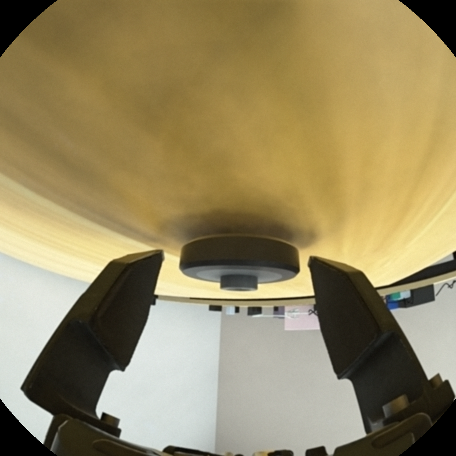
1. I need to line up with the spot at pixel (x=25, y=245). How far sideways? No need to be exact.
Left 10in
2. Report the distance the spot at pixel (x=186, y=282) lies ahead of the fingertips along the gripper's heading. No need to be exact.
4in
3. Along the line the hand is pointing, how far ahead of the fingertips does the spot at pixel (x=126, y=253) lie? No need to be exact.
1in
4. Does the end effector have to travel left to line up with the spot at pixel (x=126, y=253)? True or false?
True
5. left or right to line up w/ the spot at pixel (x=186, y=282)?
Left
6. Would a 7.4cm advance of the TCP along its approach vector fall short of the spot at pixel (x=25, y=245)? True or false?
False
